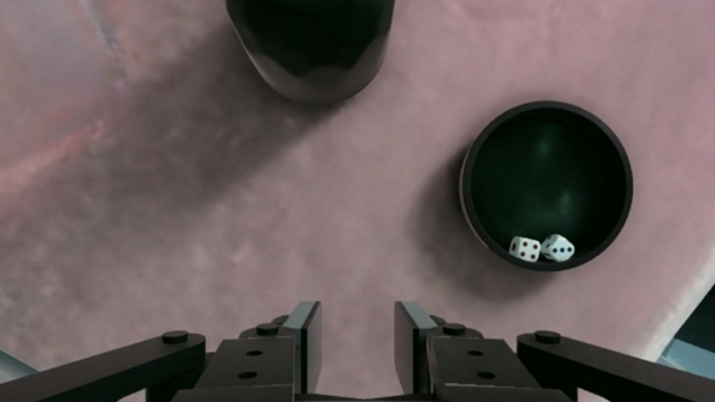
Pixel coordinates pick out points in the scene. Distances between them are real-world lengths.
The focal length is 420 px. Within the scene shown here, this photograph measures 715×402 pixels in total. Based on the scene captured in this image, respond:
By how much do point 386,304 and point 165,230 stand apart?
12.2 cm

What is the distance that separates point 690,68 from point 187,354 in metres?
0.273

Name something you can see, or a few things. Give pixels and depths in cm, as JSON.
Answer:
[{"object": "white die", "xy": [527, 245], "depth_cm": 20.6}]

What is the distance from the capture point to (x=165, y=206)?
0.712ft

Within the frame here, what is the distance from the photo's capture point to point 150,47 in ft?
0.721

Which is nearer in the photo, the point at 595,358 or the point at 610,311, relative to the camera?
the point at 595,358

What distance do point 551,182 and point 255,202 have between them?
0.154m

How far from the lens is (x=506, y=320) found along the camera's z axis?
218mm

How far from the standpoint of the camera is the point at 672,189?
22.3cm

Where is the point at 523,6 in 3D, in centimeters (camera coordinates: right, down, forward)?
(8.8, -10.2, 22.4)

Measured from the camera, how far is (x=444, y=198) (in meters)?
0.220

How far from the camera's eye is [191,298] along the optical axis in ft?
0.708

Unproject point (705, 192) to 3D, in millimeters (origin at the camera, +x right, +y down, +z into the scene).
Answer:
(183, -4, 223)

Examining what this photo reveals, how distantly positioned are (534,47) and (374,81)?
87 millimetres

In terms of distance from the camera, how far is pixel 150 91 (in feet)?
0.721

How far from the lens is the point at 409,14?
0.732 ft
